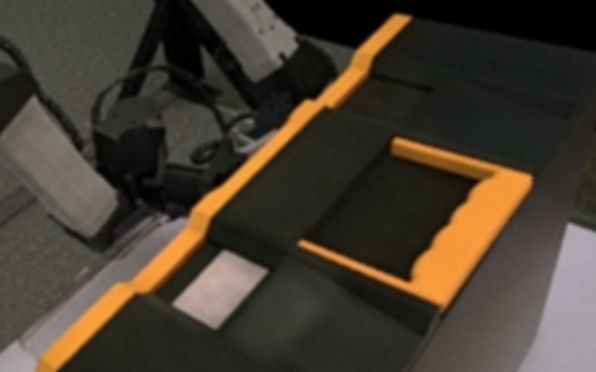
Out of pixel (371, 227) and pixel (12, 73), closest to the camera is pixel (371, 227).
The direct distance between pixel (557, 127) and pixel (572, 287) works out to 35.4 cm.
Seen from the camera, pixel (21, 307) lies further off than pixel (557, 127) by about 103.2 cm.
